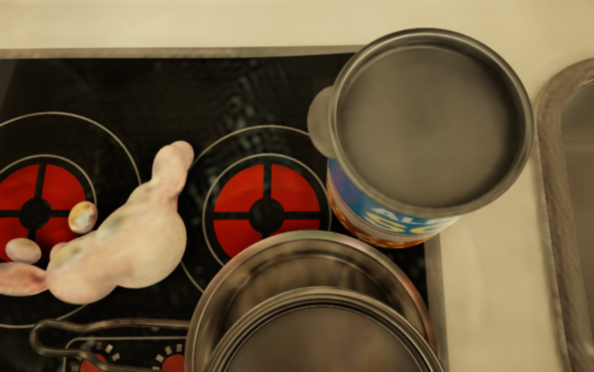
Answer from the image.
Query: how far away is the surface at (x=82, y=67) from the pink plush toy at (x=138, y=235)
Result: That's roughly 4.4 inches.
Query: If I'm looking through this camera, how far away is the pink plush toy at (x=138, y=235)?
Result: That's 7.5 inches.
Query: Camera-wise, the surface at (x=227, y=336) or the surface at (x=82, y=67), which is closer?
Result: The nearer one is the surface at (x=227, y=336).
Query: Calculate the distance from the surface at (x=529, y=356) to the surface at (x=118, y=224).
Result: I get 7.4 inches.
Query: which of the surface at (x=118, y=224) and the surface at (x=172, y=143) does the camera see from farther away
Result: Probably the surface at (x=172, y=143).
